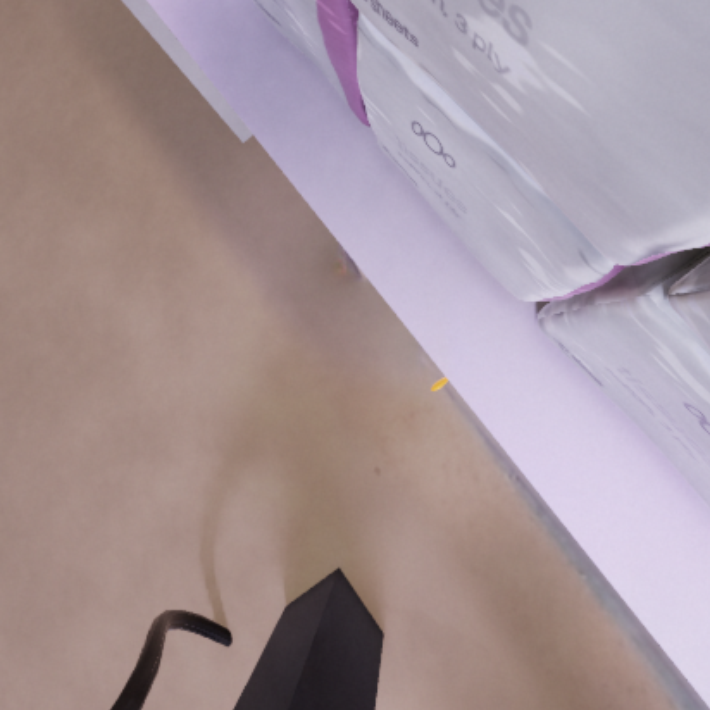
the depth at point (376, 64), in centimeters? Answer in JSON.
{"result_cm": 10.0}
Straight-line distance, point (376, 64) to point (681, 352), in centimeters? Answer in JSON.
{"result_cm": 10.6}
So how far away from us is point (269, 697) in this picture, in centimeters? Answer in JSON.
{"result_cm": 47.9}
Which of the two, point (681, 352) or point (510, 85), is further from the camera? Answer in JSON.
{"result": "point (681, 352)"}
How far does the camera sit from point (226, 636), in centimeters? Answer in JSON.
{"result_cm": 70.9}
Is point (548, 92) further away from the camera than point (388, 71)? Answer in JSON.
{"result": false}
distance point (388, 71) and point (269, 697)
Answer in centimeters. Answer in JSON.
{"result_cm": 60.4}
